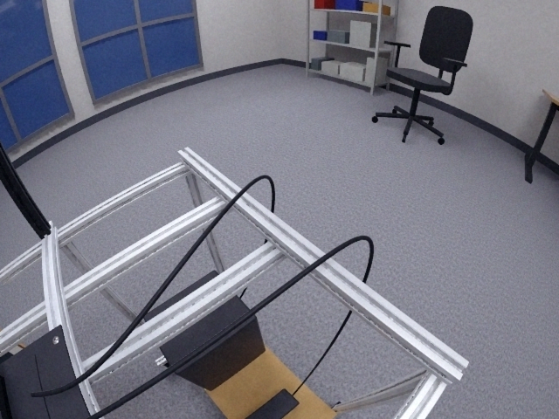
Depth to the spot at (323, 163), please. -> 1.507 meters.
Along the viewing direction, how far away is the spot at (324, 275)? -> 0.217 meters.
Of the two, the spot at (251, 250) and the spot at (171, 187), which one is farther back? -> The spot at (171, 187).
From the viewpoint of this shot, is the spot at (162, 223) under 1.8 meters away? -> Yes.
Tell me the distance between the spot at (323, 163) and the spot at (69, 353). -> 1.489 meters.
How far is the spot at (307, 384) from me, looking through this camera? -> 0.649 meters.
